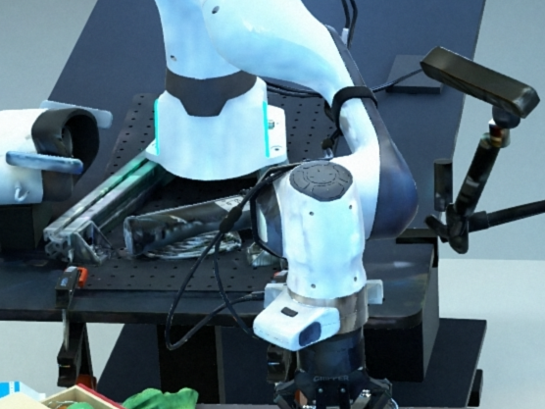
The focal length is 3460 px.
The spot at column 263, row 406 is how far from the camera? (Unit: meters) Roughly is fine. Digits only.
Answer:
4.1
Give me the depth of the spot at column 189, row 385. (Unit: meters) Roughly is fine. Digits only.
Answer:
4.4
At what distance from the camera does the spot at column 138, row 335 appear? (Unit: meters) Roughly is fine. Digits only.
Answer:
5.2
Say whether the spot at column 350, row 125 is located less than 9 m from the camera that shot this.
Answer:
Yes.
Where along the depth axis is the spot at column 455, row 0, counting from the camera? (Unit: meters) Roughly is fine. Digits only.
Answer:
5.1
